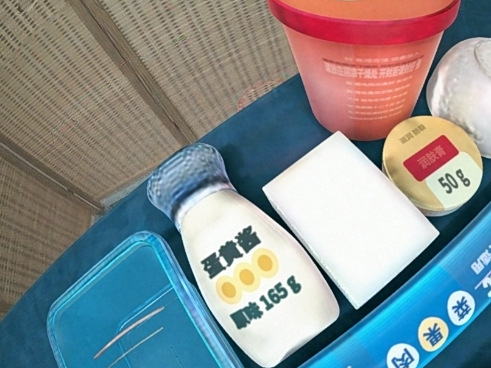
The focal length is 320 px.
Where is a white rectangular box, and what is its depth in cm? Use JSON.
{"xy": [337, 179], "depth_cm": 19.3}
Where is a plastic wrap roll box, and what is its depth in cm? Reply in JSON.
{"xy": [412, 307], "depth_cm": 15.2}
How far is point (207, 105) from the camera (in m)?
0.959
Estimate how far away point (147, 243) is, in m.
0.171
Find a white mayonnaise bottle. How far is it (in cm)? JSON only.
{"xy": [261, 309], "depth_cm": 16.2}
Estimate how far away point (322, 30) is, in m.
0.132
